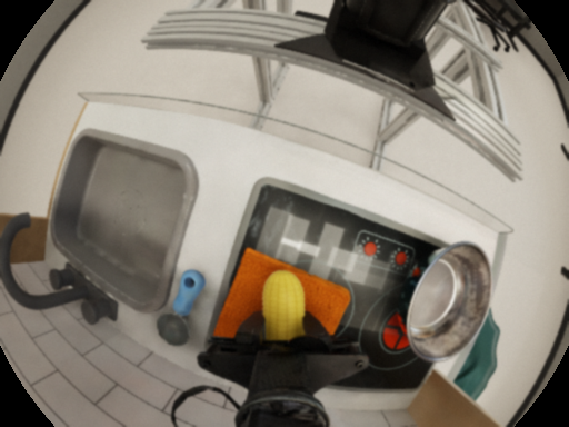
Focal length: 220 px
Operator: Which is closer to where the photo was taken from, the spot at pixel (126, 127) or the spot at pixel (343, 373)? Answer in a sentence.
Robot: That's the spot at pixel (343, 373).
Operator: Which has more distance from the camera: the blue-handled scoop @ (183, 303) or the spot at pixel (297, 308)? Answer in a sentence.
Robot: The blue-handled scoop @ (183, 303) lies farther out.
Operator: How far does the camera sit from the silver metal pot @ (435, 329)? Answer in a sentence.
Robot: That's 6.9 inches.
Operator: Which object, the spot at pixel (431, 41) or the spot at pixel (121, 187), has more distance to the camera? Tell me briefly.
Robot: The spot at pixel (431, 41).
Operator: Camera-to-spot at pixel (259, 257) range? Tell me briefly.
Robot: Roughly 7.1 inches from the viewpoint.
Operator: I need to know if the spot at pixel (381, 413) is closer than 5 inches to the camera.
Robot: no
